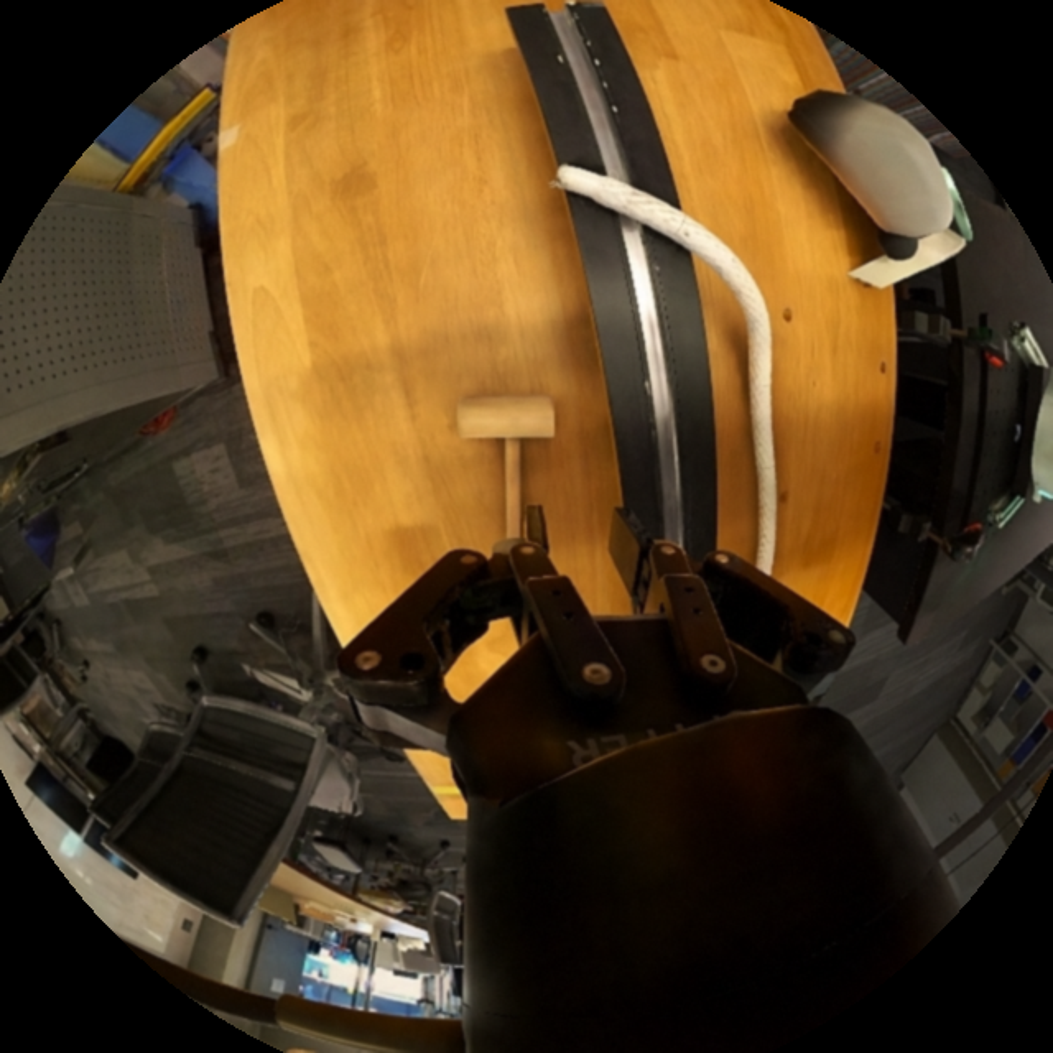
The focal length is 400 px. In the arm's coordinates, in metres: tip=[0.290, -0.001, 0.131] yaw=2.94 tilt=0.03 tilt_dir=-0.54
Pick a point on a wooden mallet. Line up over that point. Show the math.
Wooden mallet: at (471, 413)
Going straight down, the gripper lands at: (552, 450)
Offset right in the image ≈ -0.056 m
Offset up in the image ≈ 0.031 m
Image right, in the arm's axes = (cos(yaw), sin(yaw)) = (cos(2.94), sin(2.94)) = (-0.980, 0.200)
Image up, in the arm's axes = (-sin(yaw), cos(yaw)) = (-0.200, -0.980)
Move = offset right * image right + offset up * image up = -0.056 * (-0.980, 0.200) + 0.031 * (-0.200, -0.980) = (0.049, -0.042) m
New position = tip + move = (0.290, -0.001) + (0.049, -0.042) = (0.339, -0.043) m
Distance to move = sqrt(0.049^2 + (-0.042)^2) = 0.065 m
Lined up to begin with (within 0.02 m)? 0.065 >= 0.02, so no
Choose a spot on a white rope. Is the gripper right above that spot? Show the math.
White rope: at (764, 451)
Going straight down, the gripper lands at: (552, 450)
Offset right in the image ≈ 0.170 m
Offset up in the image ≈ 0.014 m
Image right, in the arm's axes = (cos(yaw), sin(yaw)) = (cos(2.94), sin(2.94)) = (-0.980, 0.200)
Image up, in the arm's axes = (-sin(yaw), cos(yaw)) = (-0.200, -0.980)
Move = offset right * image right + offset up * image up = 0.170 * (-0.980, 0.200) + 0.014 * (-0.200, -0.980) = (-0.169, 0.020) m
New position = tip + move = (0.290, -0.001) + (-0.169, 0.020) = (0.121, 0.019) m
Distance to move = sqrt((-0.169)^2 + 0.020^2) = 0.170 m
Lined up (within 0.02 m)? 0.170 >= 0.02, so no
